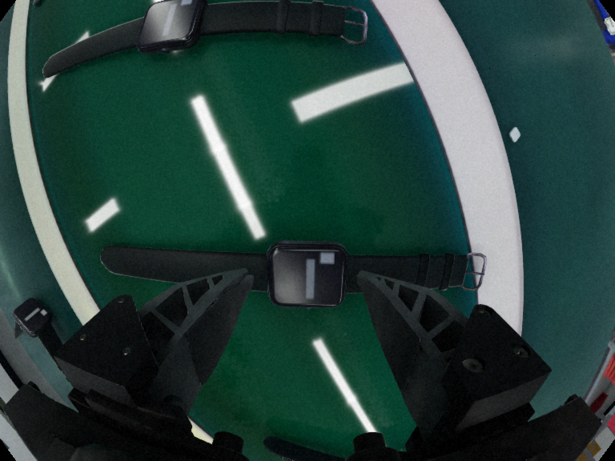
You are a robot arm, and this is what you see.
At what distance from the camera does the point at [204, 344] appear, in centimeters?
The point at [204, 344] appears at a camera distance of 7.0 cm.
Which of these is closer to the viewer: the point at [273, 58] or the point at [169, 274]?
Of the point at [273, 58] and the point at [169, 274], the one in front from the camera's view is the point at [273, 58].
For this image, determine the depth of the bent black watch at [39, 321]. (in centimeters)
The distance from the camera to the bent black watch at [39, 321] is 13.6 cm.
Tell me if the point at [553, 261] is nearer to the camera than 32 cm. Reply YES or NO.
YES.
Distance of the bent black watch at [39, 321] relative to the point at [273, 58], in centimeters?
The Euclidean distance from the point at [273, 58] to the bent black watch at [39, 321] measures 29.8 cm.
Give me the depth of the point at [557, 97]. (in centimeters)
The z-distance from the camera to the point at [557, 97] is 10.4 cm.
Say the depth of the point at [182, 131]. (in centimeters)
The point at [182, 131] sits 12.0 cm from the camera.
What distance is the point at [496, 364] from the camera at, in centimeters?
The depth of the point at [496, 364] is 3.9 cm.
